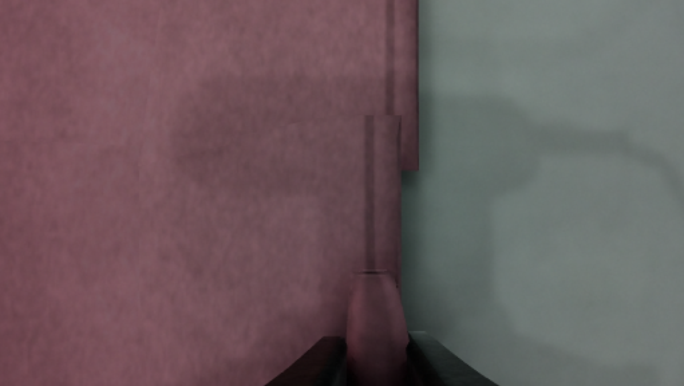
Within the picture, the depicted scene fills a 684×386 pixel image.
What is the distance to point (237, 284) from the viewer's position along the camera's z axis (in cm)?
8.5

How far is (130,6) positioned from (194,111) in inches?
1.27

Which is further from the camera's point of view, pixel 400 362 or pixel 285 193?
pixel 285 193

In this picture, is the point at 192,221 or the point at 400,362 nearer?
the point at 400,362

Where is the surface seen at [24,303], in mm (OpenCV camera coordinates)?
(-75, 26, 88)

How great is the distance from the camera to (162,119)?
88mm

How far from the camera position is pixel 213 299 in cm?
8.6

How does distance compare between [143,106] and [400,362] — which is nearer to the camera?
[400,362]

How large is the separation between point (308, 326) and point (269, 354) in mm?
12

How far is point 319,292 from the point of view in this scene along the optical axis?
3.25 inches

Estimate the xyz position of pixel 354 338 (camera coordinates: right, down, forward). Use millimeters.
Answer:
(3, 29, 69)

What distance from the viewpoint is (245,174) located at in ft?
0.284

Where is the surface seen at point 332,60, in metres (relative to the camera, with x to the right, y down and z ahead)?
(-0.002, -0.034, 0.089)

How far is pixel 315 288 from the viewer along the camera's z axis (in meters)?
0.083

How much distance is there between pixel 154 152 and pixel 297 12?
0.164 ft

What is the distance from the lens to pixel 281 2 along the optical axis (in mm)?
90

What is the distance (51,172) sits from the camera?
0.294 feet

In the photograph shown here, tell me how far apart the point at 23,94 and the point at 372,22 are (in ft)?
0.287

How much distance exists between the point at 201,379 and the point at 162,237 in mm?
36

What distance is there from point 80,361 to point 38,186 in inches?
1.69

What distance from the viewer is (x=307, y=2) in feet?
0.296
